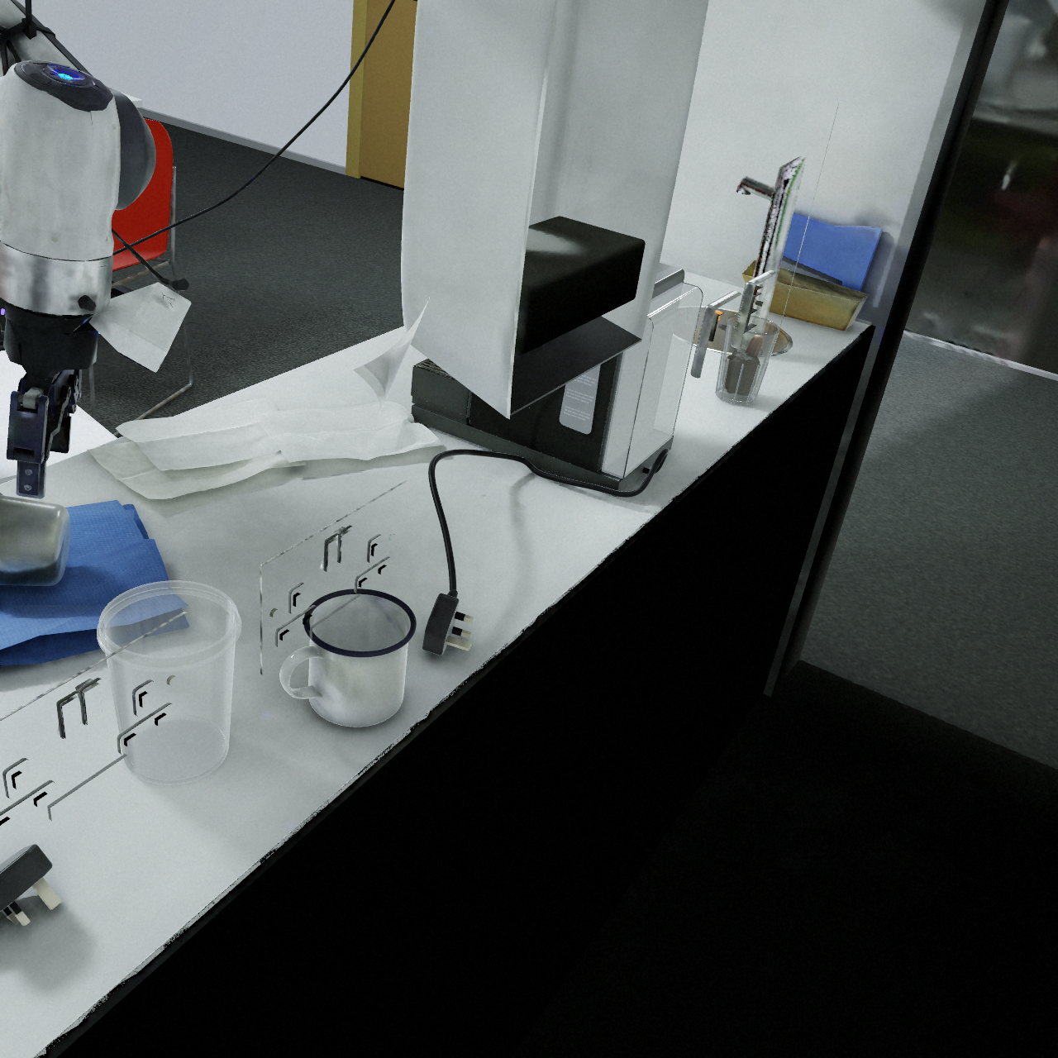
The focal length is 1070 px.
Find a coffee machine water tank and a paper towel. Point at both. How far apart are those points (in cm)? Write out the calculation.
Coffee machine water tank: pixel (673, 321), depth ≈ 125.3 cm
Paper towel: pixel (187, 440), depth ≈ 127.3 cm
Gap across the image ≈ 59.0 cm
Depth gap = 127.3 - 125.3 = 2.0 cm
Distance = sqrt(gap across the image^2 + depth gap^2) = sqrt(59.0^2 + 2.0^2) = 59.0 cm
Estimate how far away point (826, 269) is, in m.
2.013
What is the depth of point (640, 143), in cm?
98.0
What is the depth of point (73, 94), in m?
0.797
